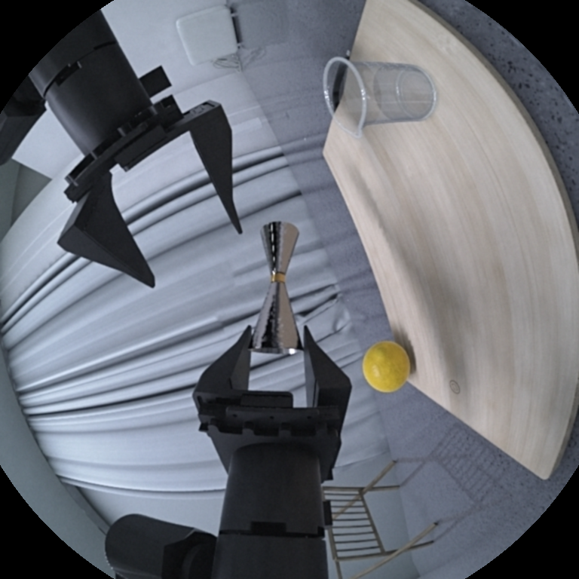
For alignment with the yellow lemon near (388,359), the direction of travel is right.
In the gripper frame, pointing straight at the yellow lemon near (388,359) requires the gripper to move down.
